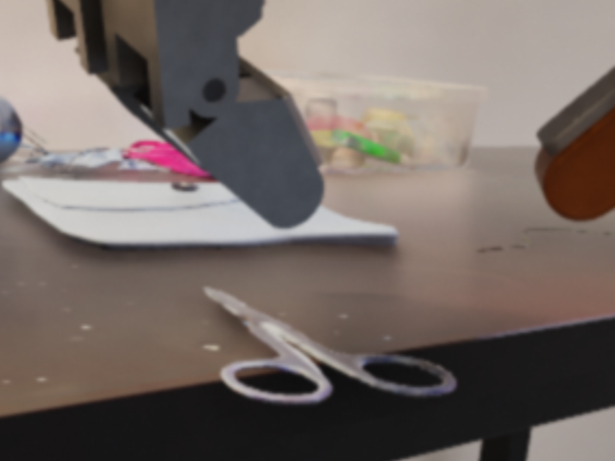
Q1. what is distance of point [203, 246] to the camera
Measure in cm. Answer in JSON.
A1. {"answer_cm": 39.3}

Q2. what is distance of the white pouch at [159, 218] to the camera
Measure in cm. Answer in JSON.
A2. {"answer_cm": 43.3}

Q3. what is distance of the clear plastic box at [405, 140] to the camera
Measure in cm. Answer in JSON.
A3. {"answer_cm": 67.4}

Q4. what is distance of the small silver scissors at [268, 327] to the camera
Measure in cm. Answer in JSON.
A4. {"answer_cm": 29.1}

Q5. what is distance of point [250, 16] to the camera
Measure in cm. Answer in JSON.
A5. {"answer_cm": 21.2}

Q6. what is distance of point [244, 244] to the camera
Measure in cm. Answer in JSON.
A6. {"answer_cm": 40.0}

